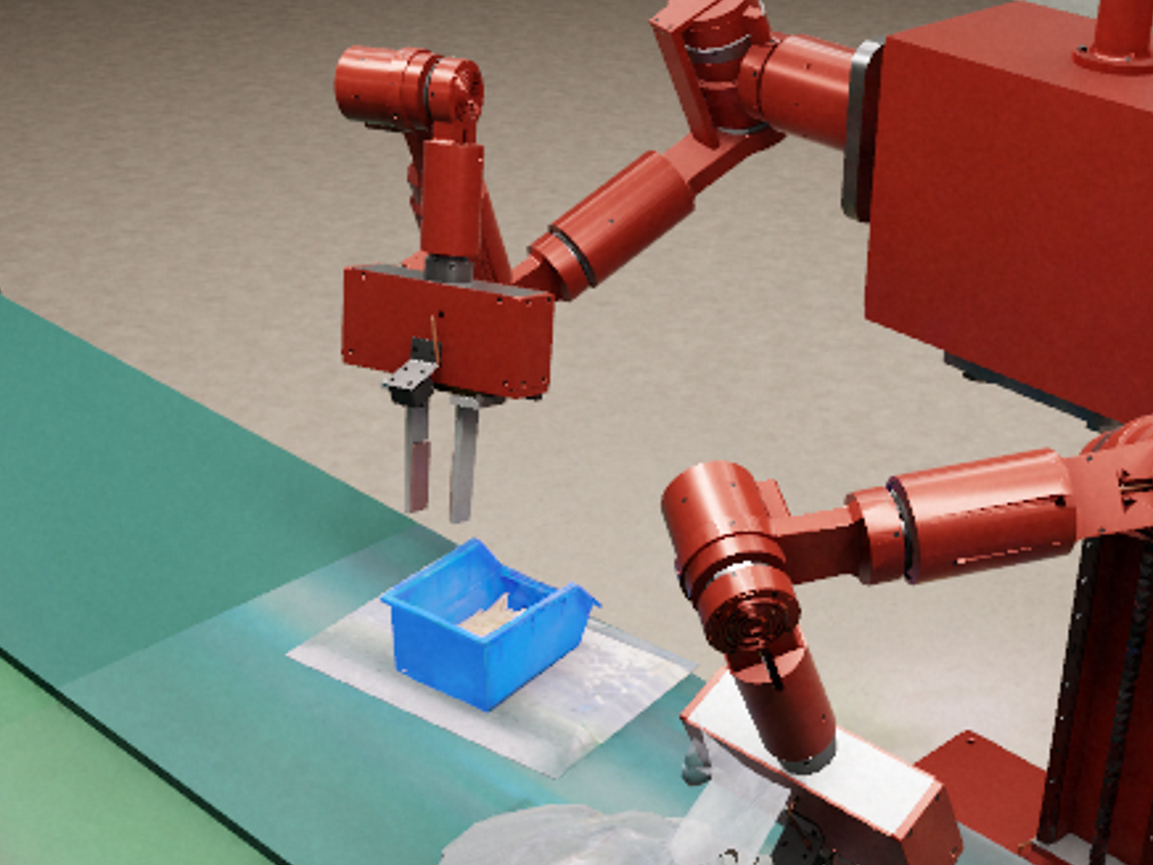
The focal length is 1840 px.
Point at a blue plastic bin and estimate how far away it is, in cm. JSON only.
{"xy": [461, 665], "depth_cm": 135.7}
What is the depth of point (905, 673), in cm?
271.6
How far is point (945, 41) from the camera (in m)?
1.352
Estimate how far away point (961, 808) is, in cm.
204.0
